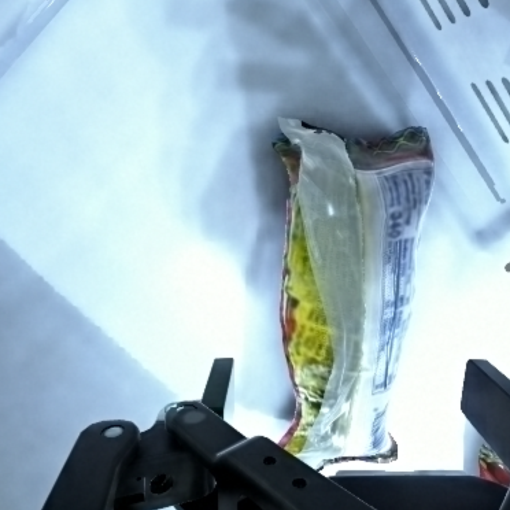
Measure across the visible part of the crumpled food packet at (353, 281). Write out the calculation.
True size ≈ 14.3 cm
Edges: (353, 138), (353, 460)
Size in pixels = 460 − 138 = 322 px
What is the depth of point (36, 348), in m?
0.215
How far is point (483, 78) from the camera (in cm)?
15.6
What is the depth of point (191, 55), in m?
0.169
